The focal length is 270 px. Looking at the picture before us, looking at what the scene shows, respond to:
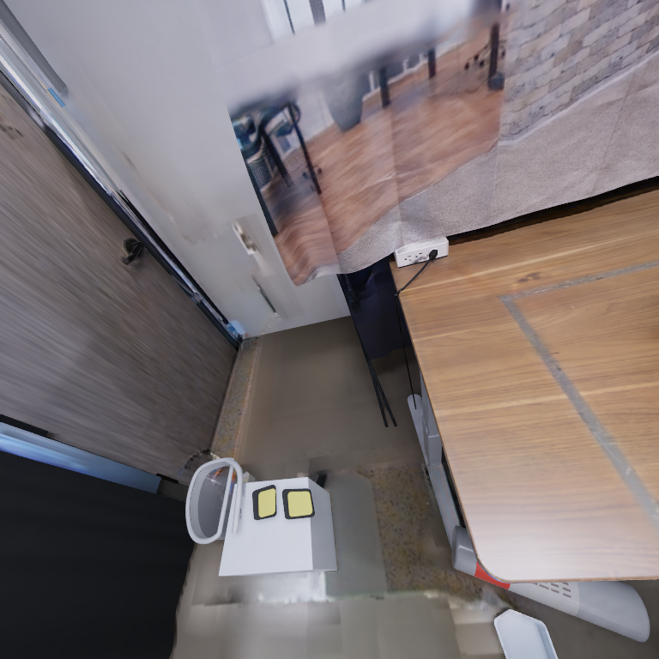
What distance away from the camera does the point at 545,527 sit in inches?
13.74

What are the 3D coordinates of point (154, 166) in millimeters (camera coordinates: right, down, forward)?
(-828, -771, 1264)

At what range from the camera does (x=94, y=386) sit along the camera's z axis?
39.50 inches

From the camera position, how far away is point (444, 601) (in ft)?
3.000

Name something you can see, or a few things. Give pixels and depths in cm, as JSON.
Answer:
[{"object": "basket", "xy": [202, 527], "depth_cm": 105.1}, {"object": "white power outlet box", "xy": [430, 250], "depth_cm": 73.5}]

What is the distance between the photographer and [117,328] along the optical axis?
113.2 cm

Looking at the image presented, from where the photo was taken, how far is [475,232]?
796mm

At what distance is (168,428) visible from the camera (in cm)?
127.7

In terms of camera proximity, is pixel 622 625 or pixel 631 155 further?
pixel 622 625

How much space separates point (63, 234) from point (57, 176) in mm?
237

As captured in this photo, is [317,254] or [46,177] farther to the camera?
[46,177]

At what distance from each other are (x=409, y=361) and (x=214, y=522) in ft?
4.018

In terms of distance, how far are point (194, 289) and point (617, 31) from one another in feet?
5.922

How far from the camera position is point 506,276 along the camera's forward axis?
0.642m

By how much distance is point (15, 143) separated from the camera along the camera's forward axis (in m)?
0.916

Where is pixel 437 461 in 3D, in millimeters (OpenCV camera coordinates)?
(445, 544, 1102)

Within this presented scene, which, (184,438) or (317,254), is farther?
(184,438)

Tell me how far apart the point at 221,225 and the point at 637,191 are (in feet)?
5.293
